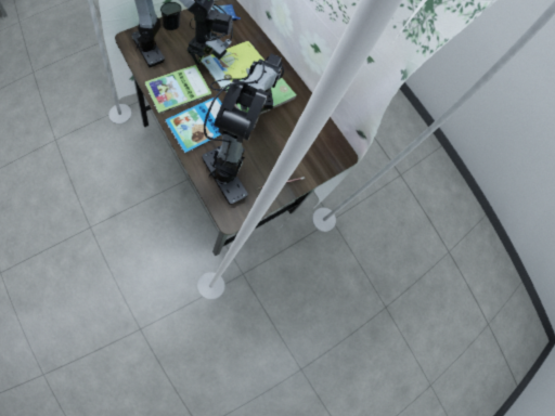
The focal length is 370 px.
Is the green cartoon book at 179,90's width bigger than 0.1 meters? yes
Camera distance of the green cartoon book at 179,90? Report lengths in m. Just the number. 1.35
